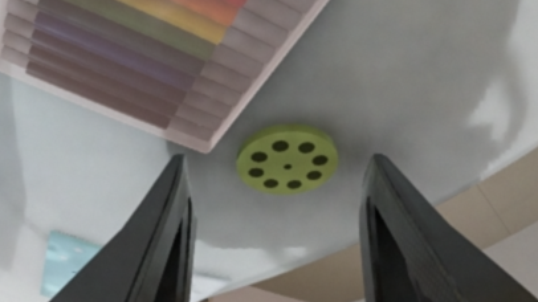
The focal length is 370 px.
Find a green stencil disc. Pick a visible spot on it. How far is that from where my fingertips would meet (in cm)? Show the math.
Where the fingertips would meet: at (277, 172), depth ≈ 10.5 cm
Green stencil disc: at (304, 164), depth ≈ 10.8 cm
Ahead = object depth - fingertip depth = 10.8 - 10.5 = 0.3 cm
Right of the fingertips ≈ 0.8 cm
Down from the fingertips ≈ -0.2 cm
Straight-line distance = sqrt(ahead^2 + right^2 + down^2) = sqrt(0.3^2 + 0.8^2 + (-0.2)^2) = 0.9 cm
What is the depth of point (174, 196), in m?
0.083
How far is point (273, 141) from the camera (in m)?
0.101
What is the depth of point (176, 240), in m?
0.096
